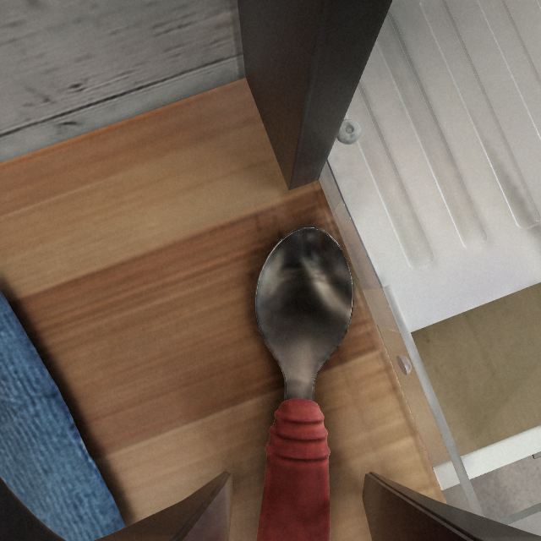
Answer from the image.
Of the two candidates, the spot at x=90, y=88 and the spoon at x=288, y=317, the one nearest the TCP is the spoon.
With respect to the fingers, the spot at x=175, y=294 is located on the left.
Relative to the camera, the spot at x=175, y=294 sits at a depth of 12.7cm.
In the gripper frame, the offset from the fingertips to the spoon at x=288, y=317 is 0.3cm to the left, 4.5cm up and 2.6cm forward.
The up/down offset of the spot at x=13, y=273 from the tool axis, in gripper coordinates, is 5.7cm up.
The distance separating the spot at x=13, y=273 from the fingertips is 11.8cm.
